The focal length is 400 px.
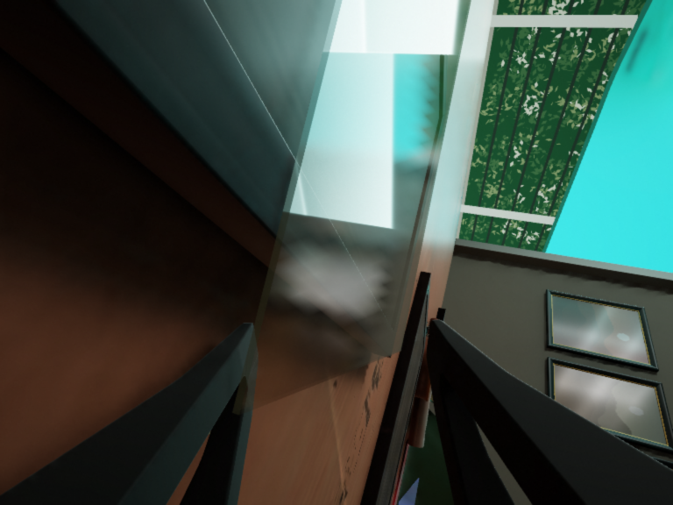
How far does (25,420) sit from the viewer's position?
0.063 m

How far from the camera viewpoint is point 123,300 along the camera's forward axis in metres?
0.077

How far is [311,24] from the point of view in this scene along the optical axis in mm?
100

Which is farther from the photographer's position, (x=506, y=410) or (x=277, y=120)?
(x=277, y=120)

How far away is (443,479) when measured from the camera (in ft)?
4.311

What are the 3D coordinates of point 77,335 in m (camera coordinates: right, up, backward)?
(-0.045, -0.014, -0.069)

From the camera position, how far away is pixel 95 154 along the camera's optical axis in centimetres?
6.6

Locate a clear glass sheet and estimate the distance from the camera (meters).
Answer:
(372, 74), 0.140 meters

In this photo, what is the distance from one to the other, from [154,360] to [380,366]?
348mm

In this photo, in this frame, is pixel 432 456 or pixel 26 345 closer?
pixel 26 345

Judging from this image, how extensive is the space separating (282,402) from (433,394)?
0.078 metres

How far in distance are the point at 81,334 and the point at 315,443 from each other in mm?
187

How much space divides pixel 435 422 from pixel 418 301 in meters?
0.983

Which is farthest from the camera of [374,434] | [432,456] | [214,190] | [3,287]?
[432,456]

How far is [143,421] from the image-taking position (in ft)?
0.215

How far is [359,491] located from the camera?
0.428m

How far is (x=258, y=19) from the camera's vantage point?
0.079 metres

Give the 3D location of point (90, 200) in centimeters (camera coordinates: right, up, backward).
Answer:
(-4.1, 0.9, -6.7)
